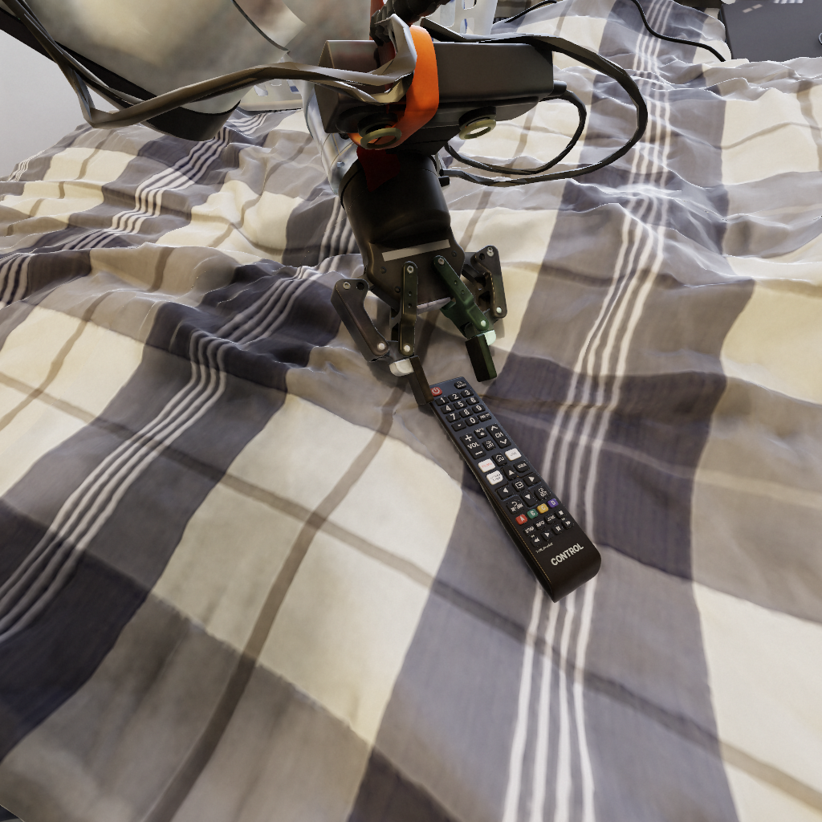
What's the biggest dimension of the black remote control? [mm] 166
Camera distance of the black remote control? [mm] 222
